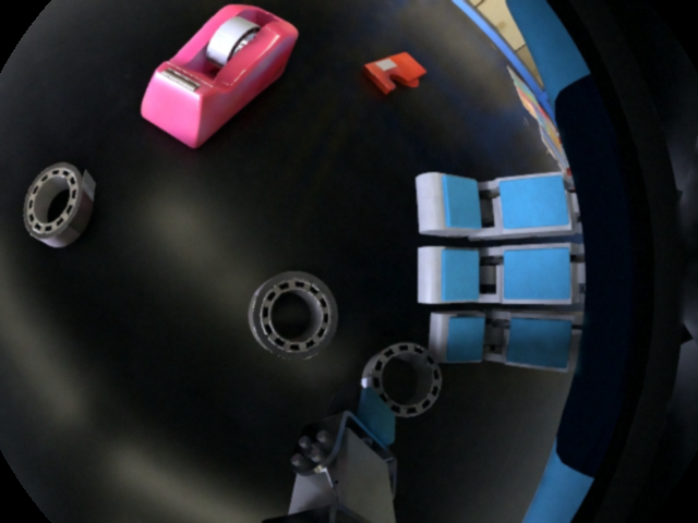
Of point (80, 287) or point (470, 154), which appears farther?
point (470, 154)

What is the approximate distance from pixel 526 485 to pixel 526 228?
0.383 metres

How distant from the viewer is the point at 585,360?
0.012 metres

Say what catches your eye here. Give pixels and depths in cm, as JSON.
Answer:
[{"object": "coloured label sheet", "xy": [526, 99], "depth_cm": 47.1}, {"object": "striped label pack", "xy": [554, 143], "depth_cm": 49.7}, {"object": "pink tape dispenser", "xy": [203, 106], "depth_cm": 10.9}, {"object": "tape roll", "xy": [67, 228], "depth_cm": 7.8}]

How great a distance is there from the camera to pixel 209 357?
0.381 ft

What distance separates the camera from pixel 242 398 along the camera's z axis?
0.119m

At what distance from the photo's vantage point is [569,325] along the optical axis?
0.090 m

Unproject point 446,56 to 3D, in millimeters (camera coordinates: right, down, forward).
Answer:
(146, -307, 310)

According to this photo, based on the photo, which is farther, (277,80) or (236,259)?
(277,80)

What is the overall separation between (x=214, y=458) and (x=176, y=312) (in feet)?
0.259

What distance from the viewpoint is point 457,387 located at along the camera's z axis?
0.188 meters

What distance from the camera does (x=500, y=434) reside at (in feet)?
0.681

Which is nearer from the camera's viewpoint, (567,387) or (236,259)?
(236,259)

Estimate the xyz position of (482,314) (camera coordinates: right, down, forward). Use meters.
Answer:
(0.065, 0.026, 0.121)

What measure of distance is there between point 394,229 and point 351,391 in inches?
4.55

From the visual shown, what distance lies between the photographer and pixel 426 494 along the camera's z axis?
0.156m

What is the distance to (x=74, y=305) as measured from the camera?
8.5cm

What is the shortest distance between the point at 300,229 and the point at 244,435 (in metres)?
0.118
